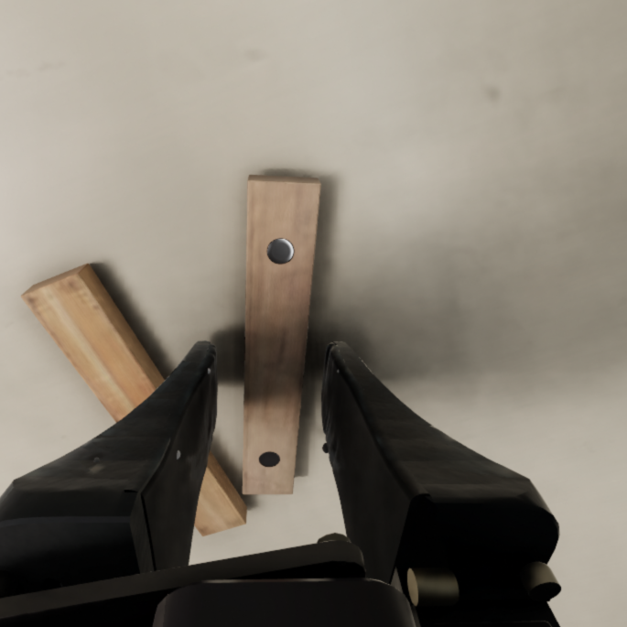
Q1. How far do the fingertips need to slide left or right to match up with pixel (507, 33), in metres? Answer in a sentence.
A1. In the left-right direction, pixel (507, 33) is displaced from the claw by 0.055 m to the right.

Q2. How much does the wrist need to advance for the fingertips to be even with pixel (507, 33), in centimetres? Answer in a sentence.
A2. Counting only the direction the gripper points, pixel (507, 33) is ahead of the jaw tips by 0.5 cm.

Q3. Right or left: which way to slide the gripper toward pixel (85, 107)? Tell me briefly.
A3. Measured against the claw, pixel (85, 107) lies left.

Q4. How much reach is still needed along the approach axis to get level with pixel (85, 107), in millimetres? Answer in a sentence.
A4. In the pointing direction, the distance still to close between the jaws and pixel (85, 107) is 5 mm.

